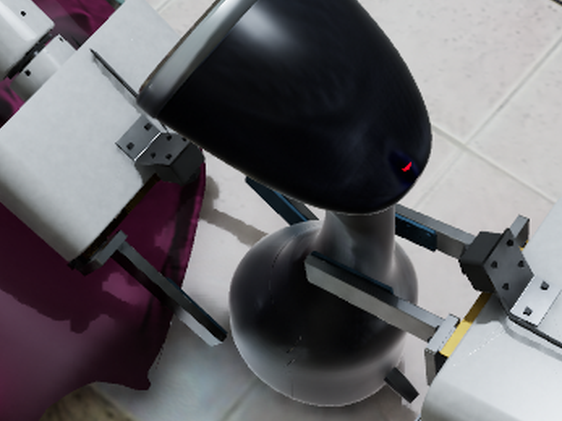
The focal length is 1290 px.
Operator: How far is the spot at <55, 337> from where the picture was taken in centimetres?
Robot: approximately 82 centimetres
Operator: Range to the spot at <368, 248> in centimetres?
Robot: approximately 71 centimetres
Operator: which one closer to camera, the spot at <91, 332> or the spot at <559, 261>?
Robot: the spot at <559, 261>
